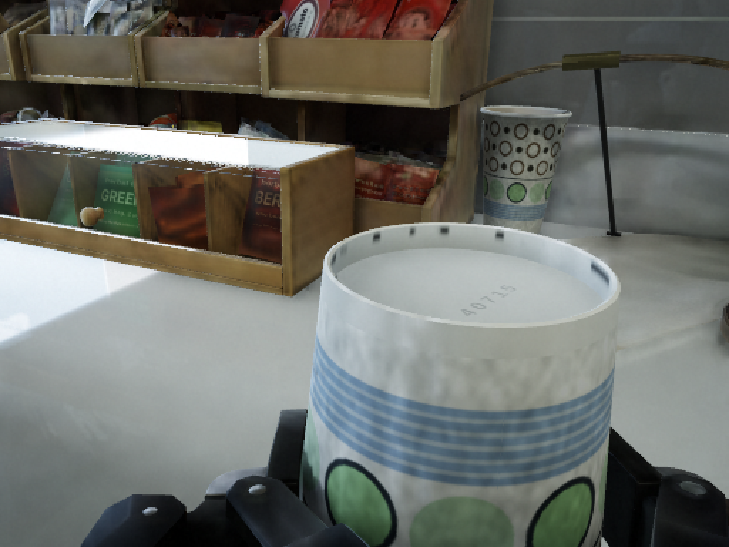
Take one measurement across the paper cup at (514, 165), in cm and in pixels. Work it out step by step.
Actual size ≈ 7.1 cm
Edge pixels: (482, 160), (555, 172)
Size in the image = √((555 − 482)² + (172 − 160)²) = 74 px
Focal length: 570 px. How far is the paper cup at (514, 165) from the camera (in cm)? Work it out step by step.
Distance from the camera = focal length × actual size / size in the image = 570 × 7.1 / 74 = 54.7 cm
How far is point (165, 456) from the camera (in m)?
0.257
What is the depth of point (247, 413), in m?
0.288
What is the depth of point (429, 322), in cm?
9.5
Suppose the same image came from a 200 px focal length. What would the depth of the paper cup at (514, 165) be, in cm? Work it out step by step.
Distance from the camera = focal length × actual size / size in the image = 200 × 7.1 / 74 = 19.2 cm
